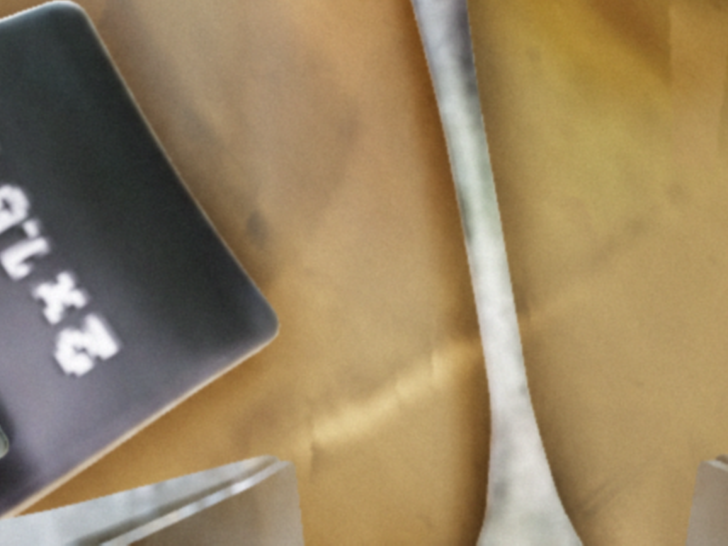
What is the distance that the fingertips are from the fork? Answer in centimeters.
Estimated at 7.1 cm.
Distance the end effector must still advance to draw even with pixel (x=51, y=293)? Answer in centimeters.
Estimated 2.9 cm.
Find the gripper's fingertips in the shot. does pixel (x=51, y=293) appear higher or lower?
Pixel (x=51, y=293) is higher in the shot.
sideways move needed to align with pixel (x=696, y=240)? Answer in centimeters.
Something like 2.8 cm to the right.
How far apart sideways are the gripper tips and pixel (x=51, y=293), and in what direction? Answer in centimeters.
Looks like 4.2 cm to the left.
